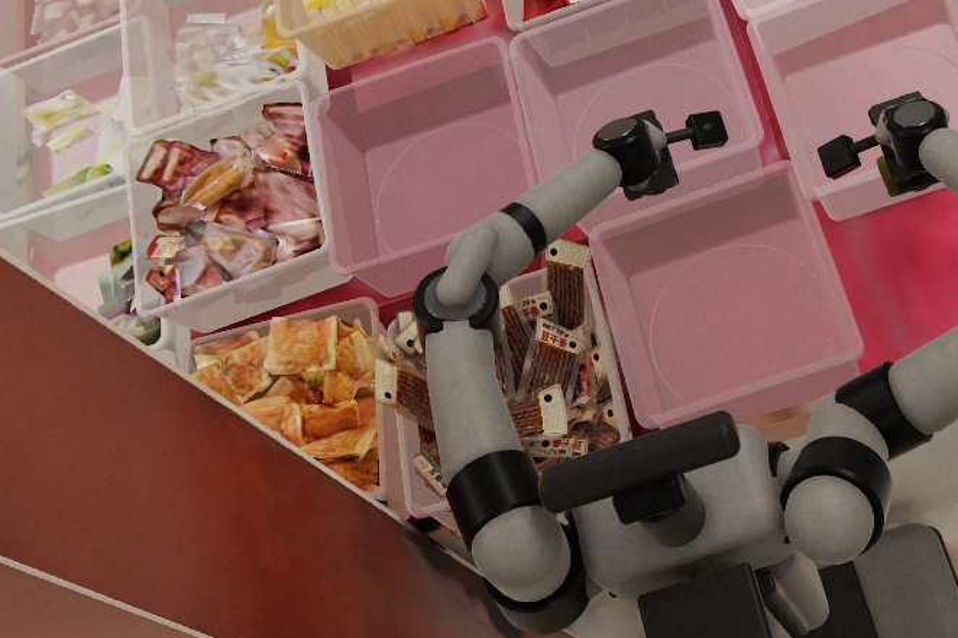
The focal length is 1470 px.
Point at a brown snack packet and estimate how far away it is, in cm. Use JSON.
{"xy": [556, 363], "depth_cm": 190.9}
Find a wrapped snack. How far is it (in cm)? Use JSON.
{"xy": [214, 187], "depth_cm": 212.0}
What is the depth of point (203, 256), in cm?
208.9
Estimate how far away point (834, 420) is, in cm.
143.5
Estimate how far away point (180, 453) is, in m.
1.361
